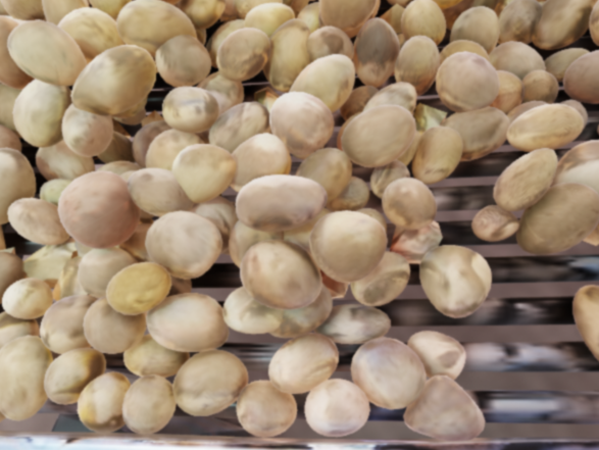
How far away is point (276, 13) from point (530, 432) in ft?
3.766

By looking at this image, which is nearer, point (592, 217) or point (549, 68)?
point (592, 217)

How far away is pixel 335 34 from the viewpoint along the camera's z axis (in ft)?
0.985

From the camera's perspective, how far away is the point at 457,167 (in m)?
0.328

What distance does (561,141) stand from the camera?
0.872ft

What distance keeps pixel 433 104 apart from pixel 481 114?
0.079 metres

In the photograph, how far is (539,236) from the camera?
25.9 cm

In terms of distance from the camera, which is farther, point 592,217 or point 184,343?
point 592,217

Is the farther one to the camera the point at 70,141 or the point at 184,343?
the point at 70,141

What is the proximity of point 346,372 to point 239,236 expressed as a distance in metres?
0.930

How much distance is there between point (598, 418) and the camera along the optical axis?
0.239 meters

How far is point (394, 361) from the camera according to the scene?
21.8cm

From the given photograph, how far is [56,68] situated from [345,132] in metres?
0.199

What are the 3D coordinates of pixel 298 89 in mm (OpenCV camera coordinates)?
(-2, -95, 280)

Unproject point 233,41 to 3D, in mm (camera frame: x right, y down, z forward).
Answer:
(-50, -131, 283)

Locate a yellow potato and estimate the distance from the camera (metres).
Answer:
[136,280], 0.212 metres

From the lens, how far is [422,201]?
232 millimetres

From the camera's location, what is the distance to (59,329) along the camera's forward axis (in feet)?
0.756
